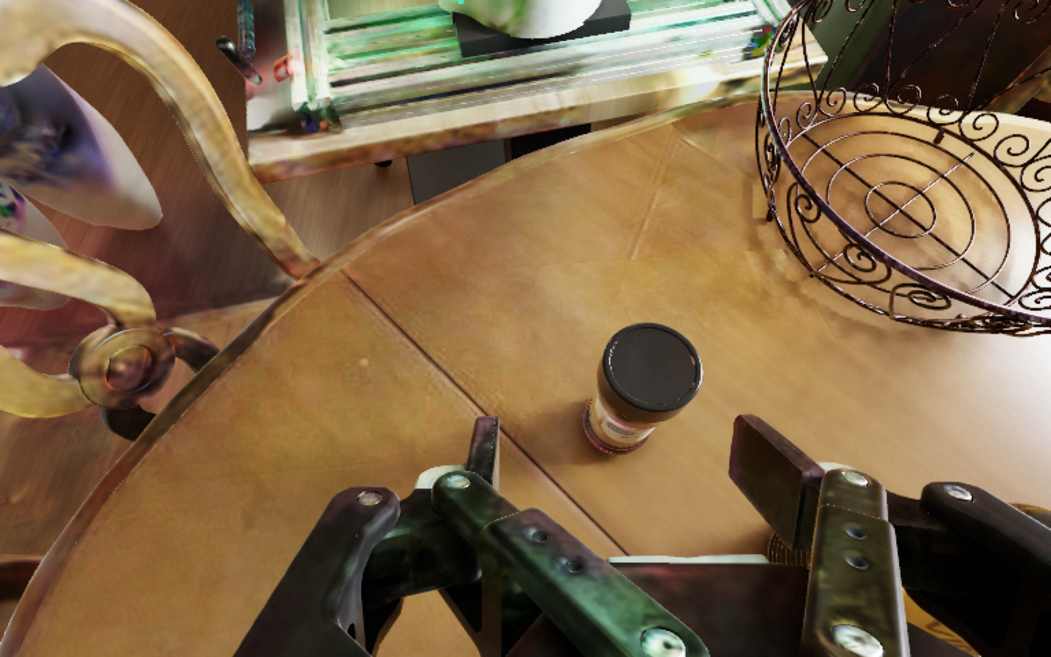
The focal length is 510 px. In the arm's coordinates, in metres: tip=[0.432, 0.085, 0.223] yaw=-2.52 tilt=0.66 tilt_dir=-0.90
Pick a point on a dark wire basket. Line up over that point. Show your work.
Dark wire basket: pixel (1011, 318)
Spot straight below the gripper: (572, 494)
Offset right in the image: about 0.231 m
Offset up in the image: about 0.077 m
Image right, in the arm's axes = (cos(yaw), sin(yaw)) = (cos(-2.52), sin(-2.52)) = (-0.813, -0.582)
Image up, in the arm's axes = (-sin(yaw), cos(yaw)) = (0.582, -0.813)
Move = offset right * image right + offset up * image up = 0.231 * (-0.813, -0.582) + 0.077 * (0.582, -0.813) = (-0.143, -0.197) m
Goal = tip + move = (0.432, 0.085) + (-0.143, -0.197) = (0.289, -0.112) m
Length of the move = sqrt((-0.143)^2 + (-0.197)^2) = 0.243 m
Lined up to begin with (within 0.02 m)? 0.243 >= 0.02, so no
